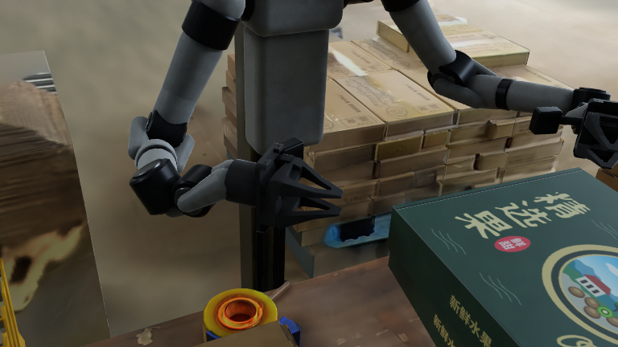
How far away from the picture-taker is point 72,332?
1459 millimetres

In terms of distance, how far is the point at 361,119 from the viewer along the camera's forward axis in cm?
216.5

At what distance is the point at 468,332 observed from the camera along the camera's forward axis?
60.2 centimetres

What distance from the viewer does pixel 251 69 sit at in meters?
1.195

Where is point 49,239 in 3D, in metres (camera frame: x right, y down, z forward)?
(-0.589, 0.151, 1.304)

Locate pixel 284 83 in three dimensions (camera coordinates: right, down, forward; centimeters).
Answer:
(-5.2, -19.0, 120.6)

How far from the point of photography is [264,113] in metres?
1.222

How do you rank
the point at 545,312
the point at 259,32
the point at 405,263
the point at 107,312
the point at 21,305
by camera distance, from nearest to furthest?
the point at 545,312, the point at 405,263, the point at 259,32, the point at 21,305, the point at 107,312

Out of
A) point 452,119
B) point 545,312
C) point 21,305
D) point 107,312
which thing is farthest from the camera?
point 452,119

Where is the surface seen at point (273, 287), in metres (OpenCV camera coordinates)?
(-0.105, 0.332, 1.678)

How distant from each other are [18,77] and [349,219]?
1260 mm

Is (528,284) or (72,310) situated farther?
(72,310)

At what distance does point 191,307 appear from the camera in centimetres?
210.2

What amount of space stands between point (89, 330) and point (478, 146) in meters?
1.644

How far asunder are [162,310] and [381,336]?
4.082 ft

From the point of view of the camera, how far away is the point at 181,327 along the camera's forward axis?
1050 mm

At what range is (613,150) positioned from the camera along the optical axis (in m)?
0.838

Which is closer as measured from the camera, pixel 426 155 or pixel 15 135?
pixel 15 135

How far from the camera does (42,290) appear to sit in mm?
1360

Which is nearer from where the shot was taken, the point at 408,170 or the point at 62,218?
the point at 62,218

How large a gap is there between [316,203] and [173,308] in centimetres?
151.6

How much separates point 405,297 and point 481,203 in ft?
1.528

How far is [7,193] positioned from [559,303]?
1.093 metres
